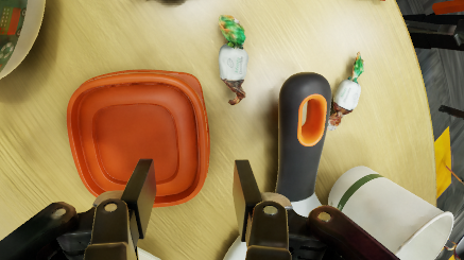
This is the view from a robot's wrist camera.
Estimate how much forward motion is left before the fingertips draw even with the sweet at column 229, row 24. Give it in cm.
Approx. 5.7 centimetres.
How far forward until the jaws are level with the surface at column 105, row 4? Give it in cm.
6.7 centimetres along the approach axis.
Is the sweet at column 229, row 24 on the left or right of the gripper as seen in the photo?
right
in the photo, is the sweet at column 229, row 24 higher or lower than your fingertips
The sweet at column 229, row 24 is higher in the photo.
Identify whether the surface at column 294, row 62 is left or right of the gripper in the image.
Right for the surface at column 294, row 62.
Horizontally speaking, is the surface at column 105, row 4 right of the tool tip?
No.
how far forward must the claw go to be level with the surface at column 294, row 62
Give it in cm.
It's 6.9 centimetres.
